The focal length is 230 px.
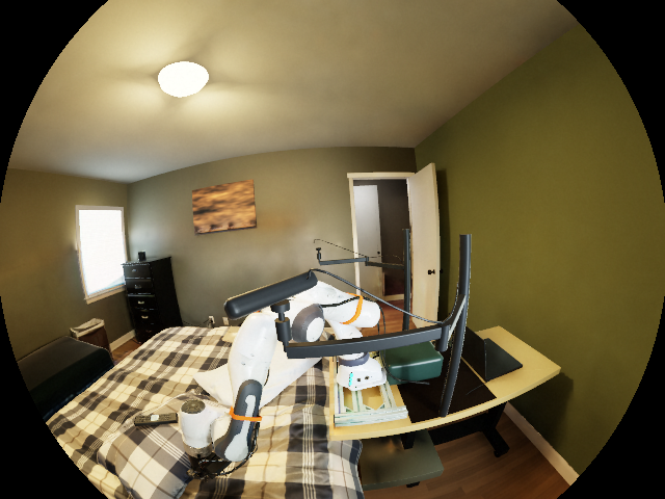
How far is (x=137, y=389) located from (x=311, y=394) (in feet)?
3.313

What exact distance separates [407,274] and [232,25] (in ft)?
5.020

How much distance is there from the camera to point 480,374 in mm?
801

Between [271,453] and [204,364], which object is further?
[204,364]

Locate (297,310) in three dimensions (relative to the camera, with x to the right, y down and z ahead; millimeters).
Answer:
(-89, 156, 574)

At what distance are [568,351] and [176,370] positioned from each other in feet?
7.609

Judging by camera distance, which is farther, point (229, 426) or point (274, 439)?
point (274, 439)

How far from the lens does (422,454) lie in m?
0.834

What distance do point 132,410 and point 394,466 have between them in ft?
4.491

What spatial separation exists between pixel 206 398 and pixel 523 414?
6.484 ft

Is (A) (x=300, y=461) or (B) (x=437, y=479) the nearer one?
(A) (x=300, y=461)

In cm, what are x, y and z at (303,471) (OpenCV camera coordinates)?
(-10.1, 78.5, 54.5)

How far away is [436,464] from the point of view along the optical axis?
74.4 cm

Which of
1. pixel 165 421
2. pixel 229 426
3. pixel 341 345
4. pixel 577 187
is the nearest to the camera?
pixel 341 345

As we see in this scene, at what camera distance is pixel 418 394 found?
0.802 metres

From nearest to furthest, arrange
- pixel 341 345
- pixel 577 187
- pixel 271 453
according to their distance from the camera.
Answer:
pixel 341 345 → pixel 271 453 → pixel 577 187

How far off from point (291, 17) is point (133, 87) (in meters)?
1.053

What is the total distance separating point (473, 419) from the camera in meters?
1.056

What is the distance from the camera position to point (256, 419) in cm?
42.8

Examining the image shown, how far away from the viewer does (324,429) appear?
0.763 meters

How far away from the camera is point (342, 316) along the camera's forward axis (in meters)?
0.762

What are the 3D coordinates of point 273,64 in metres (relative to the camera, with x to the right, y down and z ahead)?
(-0.345, -1.083, 1.025)

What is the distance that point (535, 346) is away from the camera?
3.202ft
